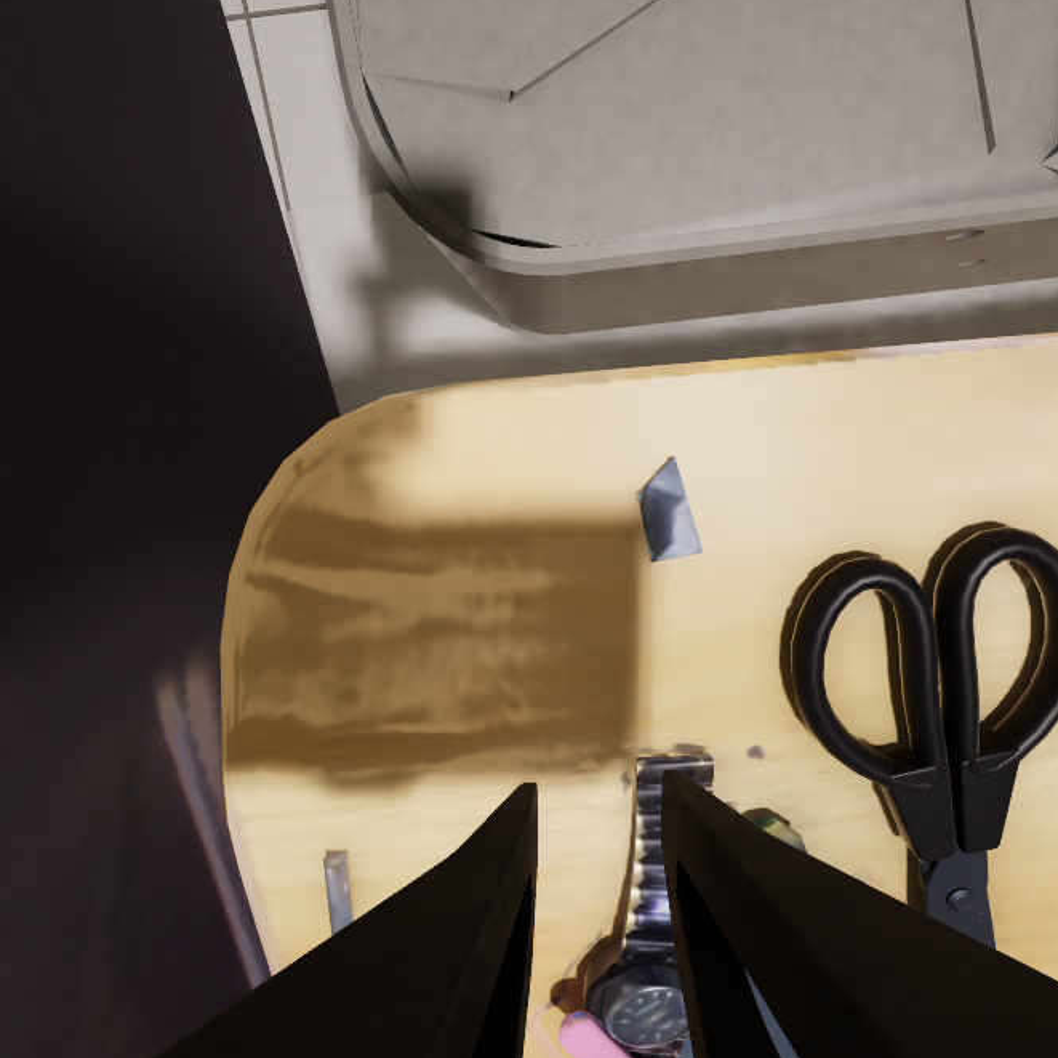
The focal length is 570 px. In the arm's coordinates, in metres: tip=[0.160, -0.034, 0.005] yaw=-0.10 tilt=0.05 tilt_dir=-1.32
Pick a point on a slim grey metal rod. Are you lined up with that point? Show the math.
Slim grey metal rod: pixel (343, 913)
Going straight down, the gripper lands at: (589, 698)
Gap right in the image ≈ -0.064 m
Gap up in the image ≈ -0.057 m
Image right, in the arm's axes = (cos(yaw), sin(yaw)) = (cos(-0.10), sin(-0.10)) = (0.995, -0.100)
Image up, in the arm's axes = (-sin(yaw), cos(yaw)) = (0.100, 0.995)
Move = gap right × image right + gap up × image up = -0.064 × (0.995, -0.100) + (-0.057) × (0.100, 0.995) = (-0.069, -0.050) m
New position = tip + move = (0.160, -0.034) + (-0.069, -0.050) = (0.091, -0.084) m
Length of the move = √((-0.069)² + (-0.050)²) = 0.085 m
Lined up (within 0.02 m)? 0.085 ≥ 0.02, so no
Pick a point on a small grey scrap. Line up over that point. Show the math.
Small grey scrap: pixel (665, 540)
Going straight down, the gripper lands at: (589, 698)
Gap right in the image ≈ 0.016 m
Gap up in the image ≈ 0.041 m
Image right, in the arm's axes = (cos(yaw), sin(yaw)) = (cos(-0.10), sin(-0.10)) = (0.995, -0.100)
Image up, in the arm's axes = (-sin(yaw), cos(yaw)) = (0.100, 0.995)
Move = gap right × image right + gap up × image up = 0.016 × (0.995, -0.100) + 0.041 × (0.100, 0.995) = (0.020, 0.039) m
New position = tip + move = (0.160, -0.034) + (0.020, 0.039) = (0.180, 0.005) m
Length of the move = √(0.020² + 0.039²) = 0.044 m
Lined up to begin with (within 0.02 m)? 0.044 ≥ 0.02, so no
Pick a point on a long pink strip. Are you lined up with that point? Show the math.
Long pink strip: pixel (594, 1047)
Going straight down, the gripper lands at: (589, 698)
Gap right in the image ≈ 0.001 m
Gap up in the image ≈ -0.094 m
Image right, in the arm's axes = (cos(yaw), sin(yaw)) = (cos(-0.10), sin(-0.10)) = (0.995, -0.100)
Image up, in the arm's axes = (-sin(yaw), cos(yaw)) = (0.100, 0.995)
Move = gap right × image right + gap up × image up = 0.001 × (0.995, -0.100) + (-0.094) × (0.100, 0.995) = (-0.008, -0.094) m
New position = tip + move = (0.160, -0.034) + (-0.008, -0.094) = (0.152, -0.128) m
Length of the move = √((-0.008)² + (-0.094)²) = 0.094 m
Lined up (within 0.02 m)? 0.094 ≥ 0.02, so no
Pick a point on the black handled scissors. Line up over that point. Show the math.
Black handled scissors: pixel (967, 810)
Going straight down, the gripper lands at: (589, 698)
Gap right in the image ≈ 0.091 m
Gap up in the image ≈ -0.025 m
Image right, in the arm's axes = (cos(yaw), sin(yaw)) = (cos(-0.10), sin(-0.10)) = (0.995, -0.100)
Image up, in the arm's axes = (-sin(yaw), cos(yaw)) = (0.100, 0.995)
Move = gap right × image right + gap up × image up = 0.091 × (0.995, -0.100) + (-0.025) × (0.100, 0.995) = (0.088, -0.034) m
New position = tip + move = (0.160, -0.034) + (0.088, -0.034) = (0.248, -0.068) m
Length of the move = √(0.088² + (-0.034)²) = 0.094 m
Lined up to begin with (within 0.02 m)? 0.094 ≥ 0.02, so no
